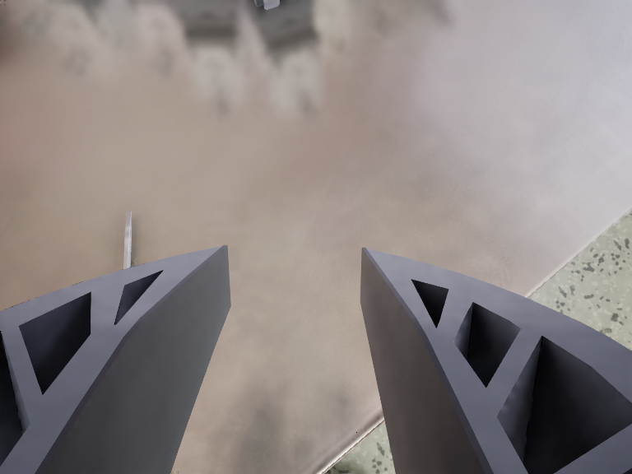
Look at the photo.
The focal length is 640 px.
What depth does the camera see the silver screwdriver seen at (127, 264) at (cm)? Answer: I'd estimate 21.2 cm.
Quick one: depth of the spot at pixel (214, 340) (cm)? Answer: About 10.1 cm from the camera.
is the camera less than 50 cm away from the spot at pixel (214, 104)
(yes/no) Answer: Yes.
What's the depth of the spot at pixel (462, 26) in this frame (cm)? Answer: About 24.6 cm.
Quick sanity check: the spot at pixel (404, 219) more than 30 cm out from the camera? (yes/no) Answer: No.
